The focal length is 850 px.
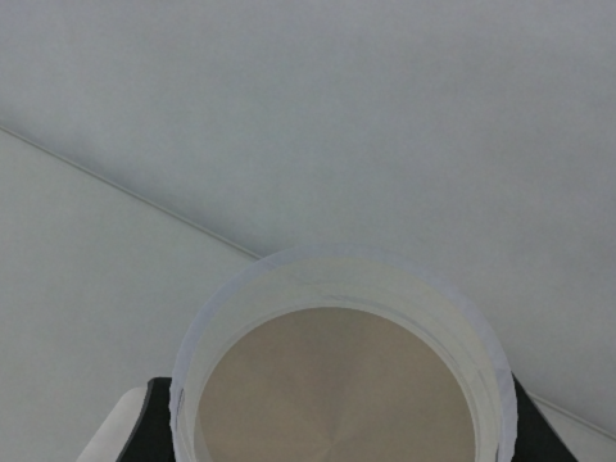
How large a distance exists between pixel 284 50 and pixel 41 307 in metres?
0.257

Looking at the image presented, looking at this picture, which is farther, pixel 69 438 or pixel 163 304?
pixel 163 304

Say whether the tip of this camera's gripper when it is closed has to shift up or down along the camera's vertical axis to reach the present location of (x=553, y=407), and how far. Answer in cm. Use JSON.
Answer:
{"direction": "down", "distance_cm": 7.5}

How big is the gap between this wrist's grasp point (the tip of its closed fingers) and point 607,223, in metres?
0.273

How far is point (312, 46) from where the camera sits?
37.8cm

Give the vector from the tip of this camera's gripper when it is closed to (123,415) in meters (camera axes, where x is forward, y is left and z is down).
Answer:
(0.228, 0.081, 0.047)

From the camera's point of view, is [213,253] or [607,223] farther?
[213,253]

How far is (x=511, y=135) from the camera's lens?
14.12 inches

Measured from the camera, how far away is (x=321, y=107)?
0.408 metres

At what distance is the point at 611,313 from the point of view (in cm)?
42.0

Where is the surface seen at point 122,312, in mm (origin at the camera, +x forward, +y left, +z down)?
(543, 119, 52)

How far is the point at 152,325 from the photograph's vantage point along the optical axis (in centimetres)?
53.9

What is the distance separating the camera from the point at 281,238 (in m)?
0.530

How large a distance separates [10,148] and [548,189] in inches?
15.60

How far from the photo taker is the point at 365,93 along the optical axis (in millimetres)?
384

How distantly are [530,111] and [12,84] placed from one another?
1.166 ft

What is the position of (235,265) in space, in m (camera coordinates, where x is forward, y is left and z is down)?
(0.564, 0.048, 0.022)

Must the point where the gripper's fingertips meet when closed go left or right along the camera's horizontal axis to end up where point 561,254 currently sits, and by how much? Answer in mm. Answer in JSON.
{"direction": "right", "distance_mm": 116}

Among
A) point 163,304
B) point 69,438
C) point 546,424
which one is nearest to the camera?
point 546,424

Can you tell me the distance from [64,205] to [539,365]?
32.7 centimetres

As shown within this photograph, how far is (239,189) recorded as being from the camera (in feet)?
1.670

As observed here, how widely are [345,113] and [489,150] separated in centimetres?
7.1

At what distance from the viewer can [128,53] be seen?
1.494 ft

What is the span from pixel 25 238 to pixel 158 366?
0.133 metres

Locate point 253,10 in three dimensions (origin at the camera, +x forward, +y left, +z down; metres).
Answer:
(0.379, 0.024, -0.098)

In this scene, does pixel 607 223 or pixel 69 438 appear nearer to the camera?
pixel 607 223

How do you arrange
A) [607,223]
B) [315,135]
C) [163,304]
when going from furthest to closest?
[163,304] → [315,135] → [607,223]
